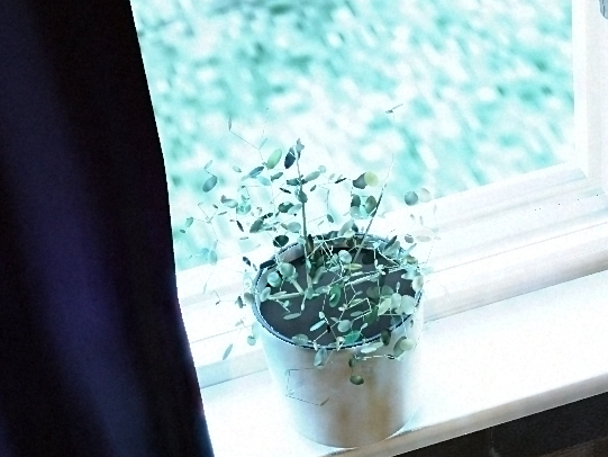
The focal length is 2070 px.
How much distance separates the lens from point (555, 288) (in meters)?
1.330

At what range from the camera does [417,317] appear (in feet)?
3.945

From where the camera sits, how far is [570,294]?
4.345 ft

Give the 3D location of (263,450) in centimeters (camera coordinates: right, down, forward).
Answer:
(-2.5, 13.5, 125.2)

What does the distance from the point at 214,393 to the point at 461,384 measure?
0.508ft

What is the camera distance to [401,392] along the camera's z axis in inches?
48.23

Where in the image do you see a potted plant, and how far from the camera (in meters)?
(352,368), 1.188 meters

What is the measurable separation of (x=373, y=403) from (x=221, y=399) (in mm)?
117

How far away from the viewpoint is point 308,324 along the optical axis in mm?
1206

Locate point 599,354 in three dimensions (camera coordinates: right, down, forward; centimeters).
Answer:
(18.4, 7.8, 128.2)

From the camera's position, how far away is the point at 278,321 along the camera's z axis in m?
1.211

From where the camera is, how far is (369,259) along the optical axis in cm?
122.7

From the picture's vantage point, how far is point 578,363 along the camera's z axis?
1.279 meters
